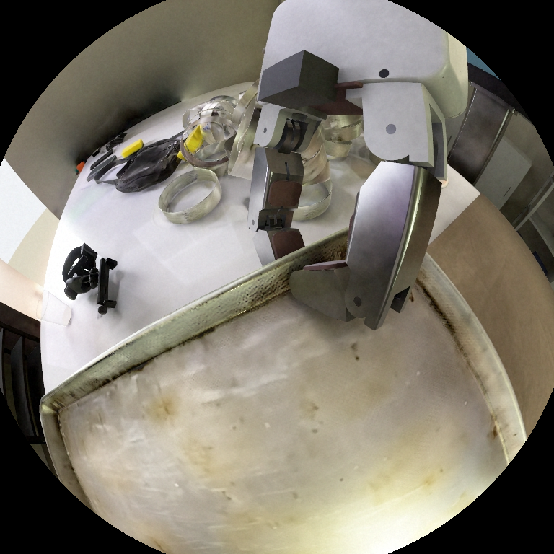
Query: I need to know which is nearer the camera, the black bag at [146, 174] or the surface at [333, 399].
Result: the surface at [333, 399]
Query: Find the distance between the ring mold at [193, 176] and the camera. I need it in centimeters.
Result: about 37.6 cm
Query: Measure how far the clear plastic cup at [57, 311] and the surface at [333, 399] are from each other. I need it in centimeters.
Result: about 48.7 cm
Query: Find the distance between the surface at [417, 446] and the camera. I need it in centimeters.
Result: about 9.0 cm
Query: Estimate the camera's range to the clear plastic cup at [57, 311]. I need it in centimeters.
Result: about 23.4 cm
